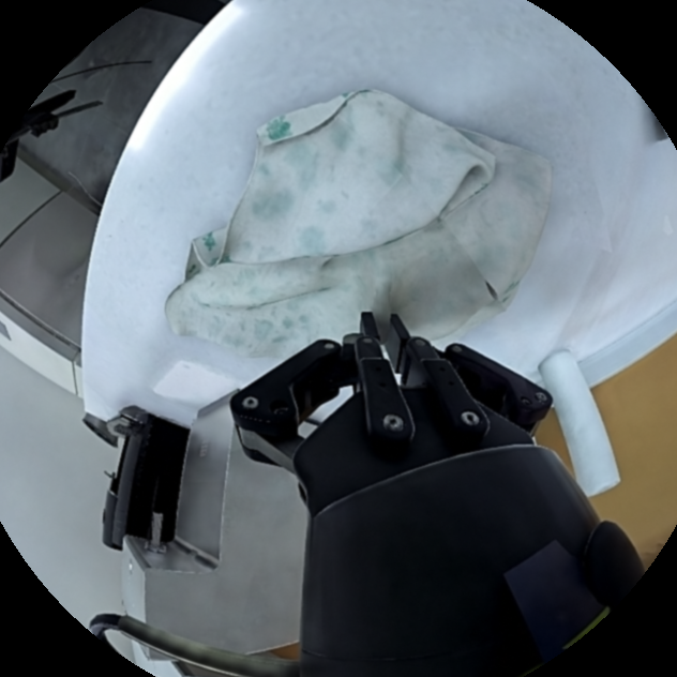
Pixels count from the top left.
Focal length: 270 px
Question: Which of the white paper towel roll at x=568, y=388 and the spot at x=162, y=493 is the camera farther from?
Answer: The spot at x=162, y=493 sits farther back.

Question: Now find how far the white paper towel roll at x=568, y=388 is from the spot at x=395, y=401. In meters, please. No need to be exact.
Answer: The distance is about 0.36 meters.

Question: Let me know the depth of the spot at x=395, y=401. In meters, please. No need to be exact.
Answer: 0.08 meters, roughly.

Question: How far is it from the spot at x=327, y=466 over to the spot at x=569, y=358? In meters, please. No need to be exact.
Answer: The distance is about 0.41 meters.

